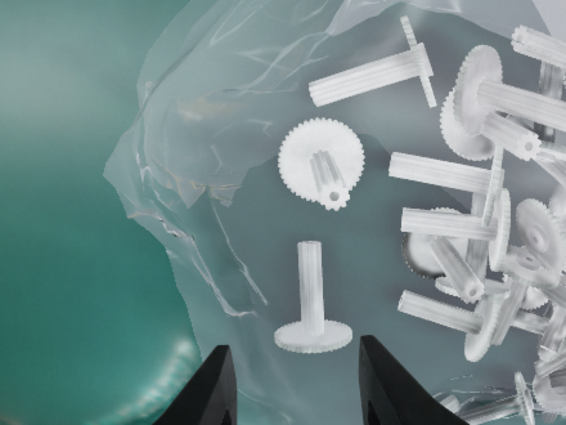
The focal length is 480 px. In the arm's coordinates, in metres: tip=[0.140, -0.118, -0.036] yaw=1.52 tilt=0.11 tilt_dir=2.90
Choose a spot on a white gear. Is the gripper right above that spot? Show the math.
White gear: pixel (322, 338)
Going straight down, the gripper lands at: (291, 301)
Error right in the image ≈ 0.007 m
Error up in the image ≈ -0.004 m
Image right, in the arm's axes = (cos(yaw), sin(yaw)) = (cos(1.52), sin(1.52)) = (0.051, 0.999)
Image up, in the arm's axes = (-sin(yaw), cos(yaw)) = (-0.999, 0.051)
Move = error right * image right + error up * image up = 0.007 * (0.051, 0.999) + (-0.004) * (-0.999, 0.051) = (0.004, 0.007) m
New position = tip + move = (0.140, -0.118) + (0.004, 0.007) = (0.144, -0.111) m
Distance to move = sqrt(0.004^2 + 0.007^2) = 0.008 m
Lined up (within 0.02 m)? 0.008 < 0.02, so yes
